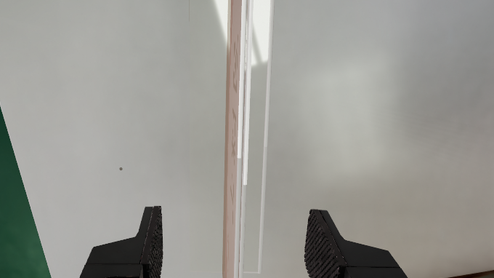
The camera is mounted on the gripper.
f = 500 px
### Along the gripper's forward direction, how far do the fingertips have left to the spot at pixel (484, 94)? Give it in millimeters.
274 millimeters

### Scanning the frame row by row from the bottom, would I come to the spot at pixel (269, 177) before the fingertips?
no

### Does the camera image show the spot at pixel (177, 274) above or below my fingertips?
below

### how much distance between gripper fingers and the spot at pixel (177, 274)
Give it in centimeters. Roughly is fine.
34 centimeters

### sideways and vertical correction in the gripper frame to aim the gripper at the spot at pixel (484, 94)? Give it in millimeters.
236 millimeters to the right; 15 millimeters down

